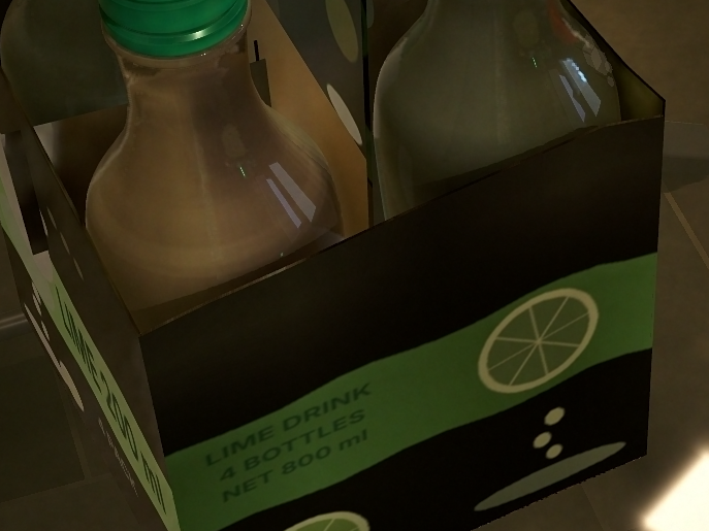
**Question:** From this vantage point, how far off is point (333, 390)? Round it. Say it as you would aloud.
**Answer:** forty-one centimetres

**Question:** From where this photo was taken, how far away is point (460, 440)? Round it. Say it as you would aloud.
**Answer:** forty-four centimetres

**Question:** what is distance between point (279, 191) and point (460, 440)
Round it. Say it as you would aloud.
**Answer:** eight centimetres

